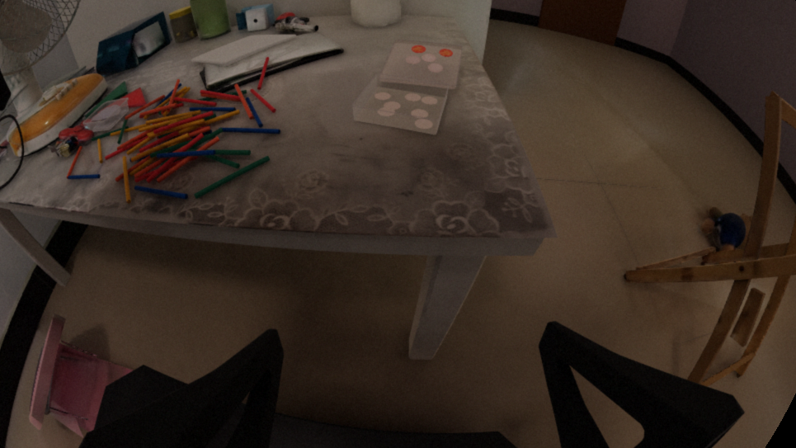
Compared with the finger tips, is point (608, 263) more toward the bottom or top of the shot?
Top
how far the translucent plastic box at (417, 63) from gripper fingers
352 mm
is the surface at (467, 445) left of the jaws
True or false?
False
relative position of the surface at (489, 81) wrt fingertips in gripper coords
130 mm right / 86 mm up / 340 mm forward
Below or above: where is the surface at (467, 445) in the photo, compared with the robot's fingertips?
Below
